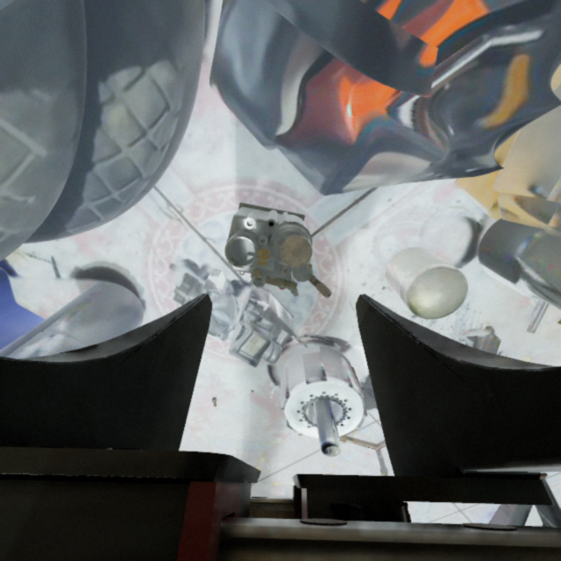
> Does the silver cylindrical machine component seen at (329, 384) lie beyond 0.54 m of the camera? (Y/N)
N
> For the log: distance between the grey carburetor seen at (280, 240) and the silver cylindrical machine component seen at (329, 384) in m? No need to be exact.
0.18
> The grey carburetor seen at (280, 240) — depth in m? No need to be exact.
0.22
> Distance from camera to the grey piston seen at (425, 297): does it exceed 0.1 m? (Y/N)
Y
> Quick sanity check: the spot at pixel (124, 365) more than 0.1 m out from the camera? (Y/N)
N
